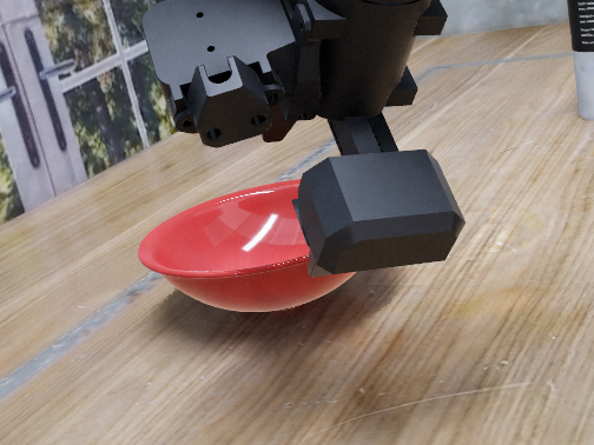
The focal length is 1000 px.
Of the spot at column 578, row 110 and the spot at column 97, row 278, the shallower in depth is the spot at column 97, row 278.
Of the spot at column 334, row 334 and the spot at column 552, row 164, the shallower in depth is the spot at column 334, row 334.
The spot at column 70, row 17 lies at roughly 106.3 centimeters from the camera.
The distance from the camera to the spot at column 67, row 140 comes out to 105.2 centimeters.
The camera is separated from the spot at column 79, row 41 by 107.6 centimeters.
